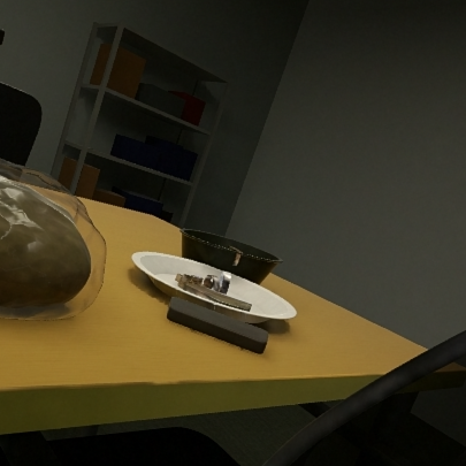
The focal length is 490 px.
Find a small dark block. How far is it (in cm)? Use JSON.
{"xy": [201, 322], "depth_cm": 50.1}
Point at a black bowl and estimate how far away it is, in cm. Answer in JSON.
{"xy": [258, 269], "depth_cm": 77.8}
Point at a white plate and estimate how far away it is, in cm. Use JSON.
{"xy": [239, 303], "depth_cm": 61.3}
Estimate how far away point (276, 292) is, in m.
0.881
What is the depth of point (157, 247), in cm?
92.1
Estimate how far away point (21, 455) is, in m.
0.482
